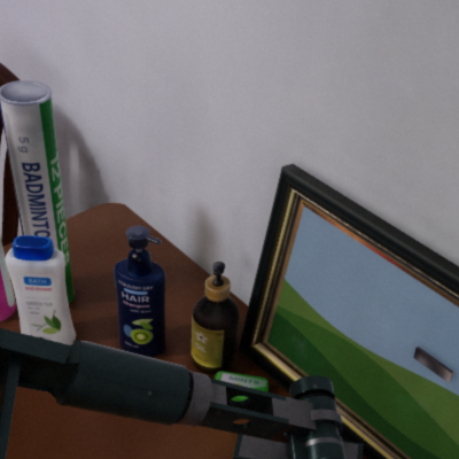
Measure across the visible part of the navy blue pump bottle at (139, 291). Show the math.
Physical span ≈ 7.4 cm
Opposite edges: (116, 291), (165, 291)
Span in the image = 165 - 116 = 49 px
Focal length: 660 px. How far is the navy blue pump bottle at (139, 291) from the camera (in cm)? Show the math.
Distance = focal length * physical span / span in the image = 660 * 7.4 / 49 = 99.7 cm
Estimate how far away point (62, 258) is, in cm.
97.7
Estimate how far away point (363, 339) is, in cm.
94.7
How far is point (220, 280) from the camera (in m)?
0.988
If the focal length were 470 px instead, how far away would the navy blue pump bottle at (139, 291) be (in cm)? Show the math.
Distance = focal length * physical span / span in the image = 470 * 7.4 / 49 = 71.0 cm
